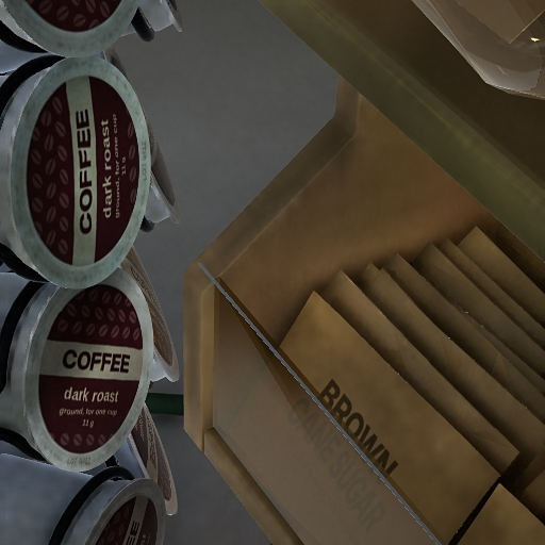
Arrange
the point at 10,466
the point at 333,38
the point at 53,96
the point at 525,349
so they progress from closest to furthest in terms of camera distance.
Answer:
1. the point at 333,38
2. the point at 53,96
3. the point at 525,349
4. the point at 10,466

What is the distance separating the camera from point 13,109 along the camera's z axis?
1.060ft

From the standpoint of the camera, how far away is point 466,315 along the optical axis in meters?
0.358

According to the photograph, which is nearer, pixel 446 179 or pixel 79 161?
pixel 79 161

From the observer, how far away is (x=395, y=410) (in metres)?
0.337

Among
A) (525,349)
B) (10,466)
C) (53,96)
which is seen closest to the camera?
(53,96)

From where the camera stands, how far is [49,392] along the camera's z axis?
0.363 m

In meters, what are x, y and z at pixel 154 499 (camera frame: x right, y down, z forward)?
(-0.033, 0.063, 0.435)

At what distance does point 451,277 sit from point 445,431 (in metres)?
0.051

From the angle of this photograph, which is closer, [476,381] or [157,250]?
[476,381]

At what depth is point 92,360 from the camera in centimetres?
37.4

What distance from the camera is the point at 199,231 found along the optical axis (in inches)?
25.04

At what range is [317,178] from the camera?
1.115 ft

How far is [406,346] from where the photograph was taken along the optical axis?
34.6cm

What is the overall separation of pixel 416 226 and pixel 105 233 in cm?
7.4

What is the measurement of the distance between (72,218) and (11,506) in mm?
116

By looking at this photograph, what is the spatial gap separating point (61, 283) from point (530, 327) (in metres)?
0.106

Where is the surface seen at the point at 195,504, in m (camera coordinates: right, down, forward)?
(-0.026, 0.078, 0.532)

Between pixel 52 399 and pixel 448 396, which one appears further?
pixel 52 399

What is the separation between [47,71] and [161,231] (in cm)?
31.1

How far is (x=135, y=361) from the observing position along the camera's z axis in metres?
0.391

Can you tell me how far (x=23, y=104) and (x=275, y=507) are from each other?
0.107 metres

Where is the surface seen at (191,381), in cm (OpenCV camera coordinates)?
(-1.9, 2.5, 36.6)
